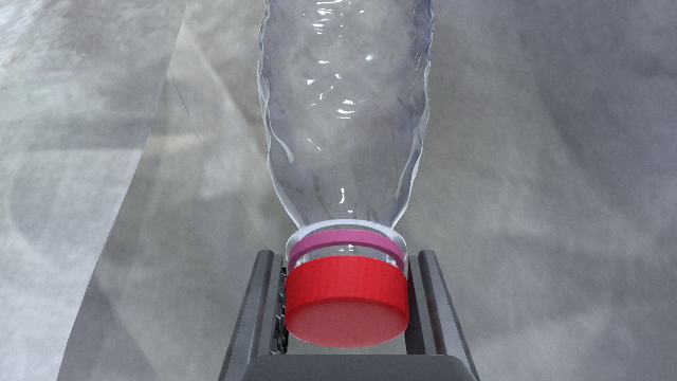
Find the depth of the surface at x=400, y=368. Give it in millimeters.

~64 millimetres.

distance the red plastic bottle cap at x=372, y=308 and the surface at x=133, y=209
Give it in millimeters.

~96 millimetres.

depth check: the red plastic bottle cap at x=372, y=308 vs the surface at x=582, y=77, which is farther

The surface at x=582, y=77.

